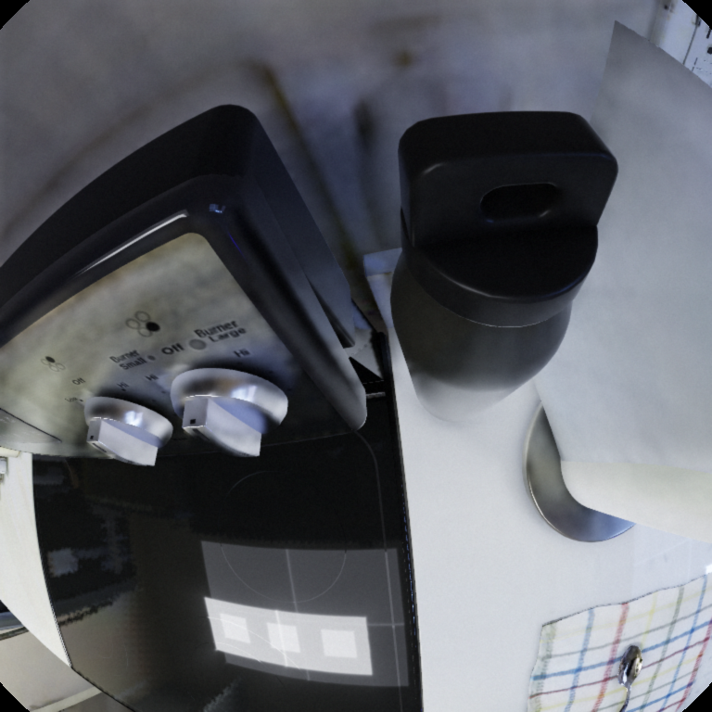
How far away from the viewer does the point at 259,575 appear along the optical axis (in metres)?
0.298

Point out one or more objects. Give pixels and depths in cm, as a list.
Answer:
- paper towel holder (594,527): 22.4 cm

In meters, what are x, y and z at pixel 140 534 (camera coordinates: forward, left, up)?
(0.342, 0.294, -0.244)

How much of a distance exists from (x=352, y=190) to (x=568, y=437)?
0.241m

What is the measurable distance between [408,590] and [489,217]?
32.6 cm

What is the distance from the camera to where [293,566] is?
0.964ft

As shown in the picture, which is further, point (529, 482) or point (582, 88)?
point (529, 482)

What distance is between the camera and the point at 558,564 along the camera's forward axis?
0.237 m

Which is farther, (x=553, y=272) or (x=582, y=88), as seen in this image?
(x=582, y=88)

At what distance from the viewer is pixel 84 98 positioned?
0.082 meters

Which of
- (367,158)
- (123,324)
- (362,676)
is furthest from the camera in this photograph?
(362,676)

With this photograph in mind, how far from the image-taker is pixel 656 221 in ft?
0.251

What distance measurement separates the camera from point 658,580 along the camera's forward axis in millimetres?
193

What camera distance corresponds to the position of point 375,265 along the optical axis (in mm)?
238

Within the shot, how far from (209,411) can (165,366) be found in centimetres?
2.7

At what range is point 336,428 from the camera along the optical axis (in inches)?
7.51

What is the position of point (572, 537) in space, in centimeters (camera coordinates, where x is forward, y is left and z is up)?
(22.8, -19.8, -16.6)

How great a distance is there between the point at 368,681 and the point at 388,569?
15.3 cm
